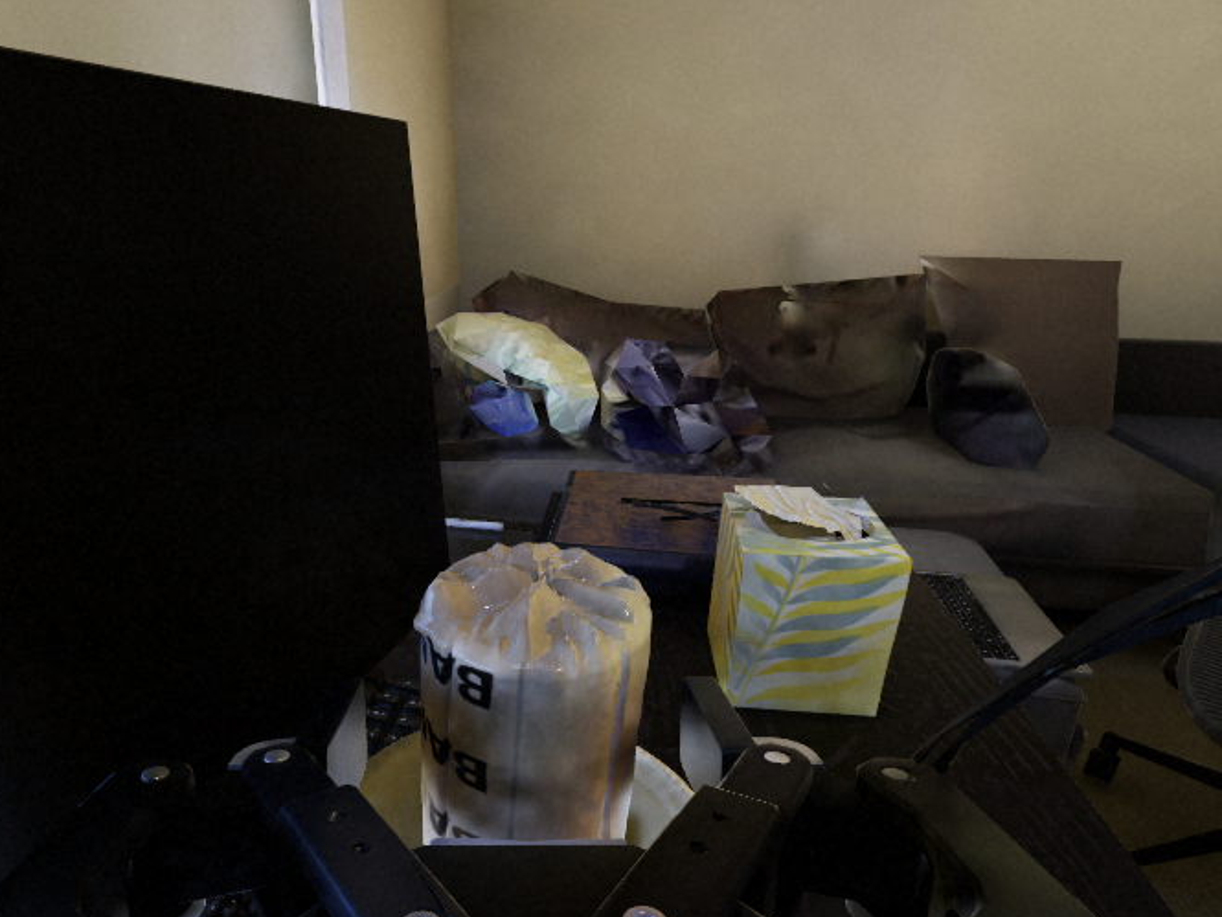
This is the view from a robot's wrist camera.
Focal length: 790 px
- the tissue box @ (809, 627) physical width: 6 inches.
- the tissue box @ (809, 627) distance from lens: 22 inches.
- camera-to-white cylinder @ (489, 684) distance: 6 inches.
